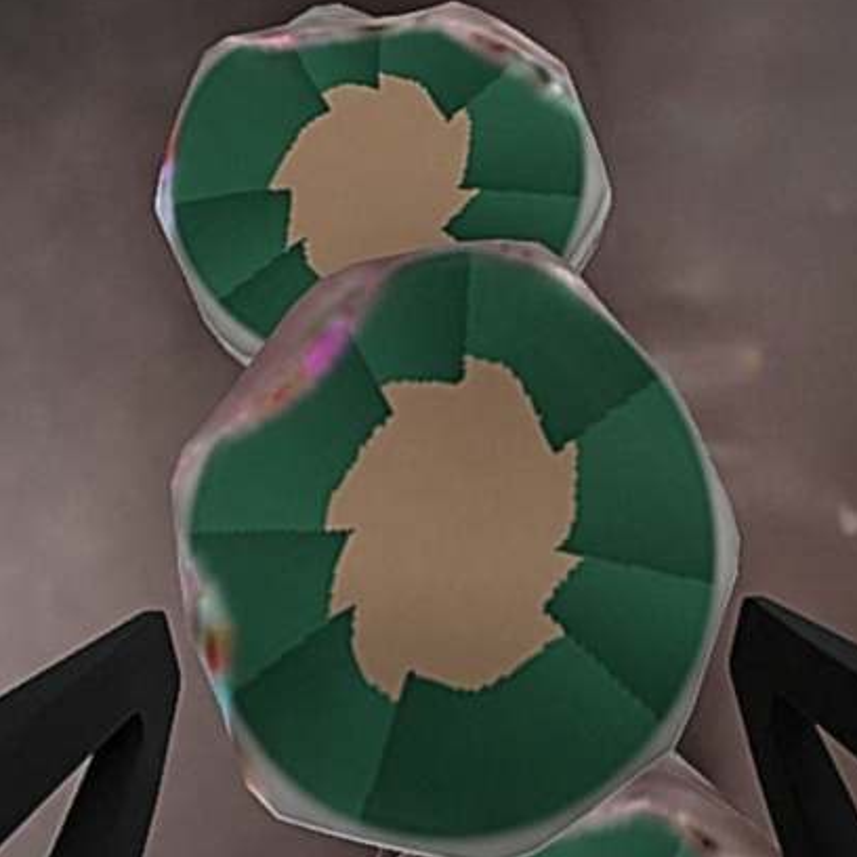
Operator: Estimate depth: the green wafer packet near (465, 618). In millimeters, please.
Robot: 112 mm.
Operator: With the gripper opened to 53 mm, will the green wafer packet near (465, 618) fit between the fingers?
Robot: No.
